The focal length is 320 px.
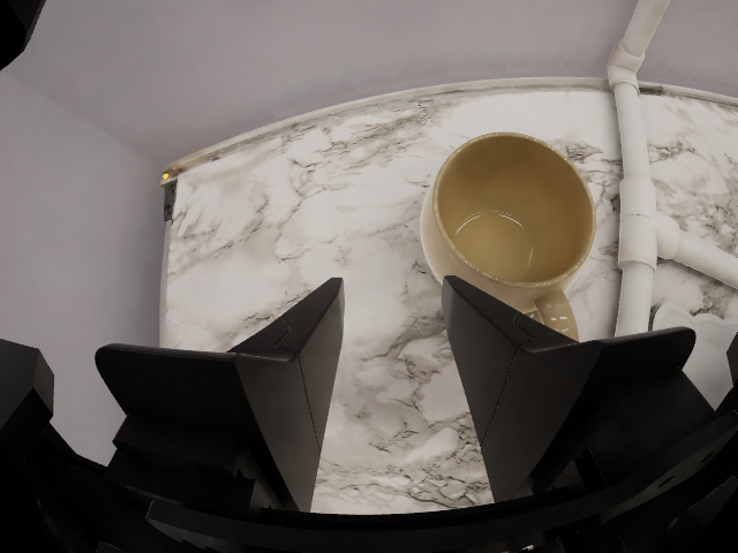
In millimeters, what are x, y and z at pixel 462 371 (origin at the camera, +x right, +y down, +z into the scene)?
(28, 28, 90)

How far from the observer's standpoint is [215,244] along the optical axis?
11.24 inches

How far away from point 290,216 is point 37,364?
0.25 meters

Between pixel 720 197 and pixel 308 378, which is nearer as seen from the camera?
pixel 308 378

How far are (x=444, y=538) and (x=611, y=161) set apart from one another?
315 mm

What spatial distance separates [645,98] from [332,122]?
346 millimetres

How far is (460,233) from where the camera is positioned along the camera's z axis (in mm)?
232

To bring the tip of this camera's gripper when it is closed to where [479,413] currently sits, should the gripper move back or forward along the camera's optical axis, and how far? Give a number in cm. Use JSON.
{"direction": "back", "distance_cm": 3.3}

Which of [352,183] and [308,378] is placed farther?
[352,183]

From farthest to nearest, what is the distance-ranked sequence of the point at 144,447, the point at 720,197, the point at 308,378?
the point at 720,197 → the point at 308,378 → the point at 144,447

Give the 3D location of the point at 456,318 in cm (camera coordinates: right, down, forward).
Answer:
(2.6, 1.3, 9.4)

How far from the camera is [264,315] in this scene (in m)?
0.26

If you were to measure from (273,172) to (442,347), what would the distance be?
0.713 ft

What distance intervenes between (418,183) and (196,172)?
0.804 feet

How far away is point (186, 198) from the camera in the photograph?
1.017 ft

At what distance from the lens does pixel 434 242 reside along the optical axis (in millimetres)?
161

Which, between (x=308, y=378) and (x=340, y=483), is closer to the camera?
(x=308, y=378)

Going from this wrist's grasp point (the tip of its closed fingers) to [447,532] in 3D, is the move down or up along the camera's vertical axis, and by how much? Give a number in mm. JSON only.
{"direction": "down", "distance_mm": 23}

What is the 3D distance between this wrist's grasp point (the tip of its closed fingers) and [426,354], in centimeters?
12.7

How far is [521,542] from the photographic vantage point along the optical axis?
27mm

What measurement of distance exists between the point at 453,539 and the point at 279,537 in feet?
0.06

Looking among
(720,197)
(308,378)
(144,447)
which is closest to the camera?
(144,447)

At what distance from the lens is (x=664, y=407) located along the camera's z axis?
0.03 m

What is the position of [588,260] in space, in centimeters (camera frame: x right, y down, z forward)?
(17.0, -1.2, 21.1)

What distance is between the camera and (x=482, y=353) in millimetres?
76

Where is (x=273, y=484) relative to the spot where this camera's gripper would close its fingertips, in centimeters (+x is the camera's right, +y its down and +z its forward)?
(-2.7, 3.5, -6.0)

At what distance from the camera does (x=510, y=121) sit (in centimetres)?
25.0
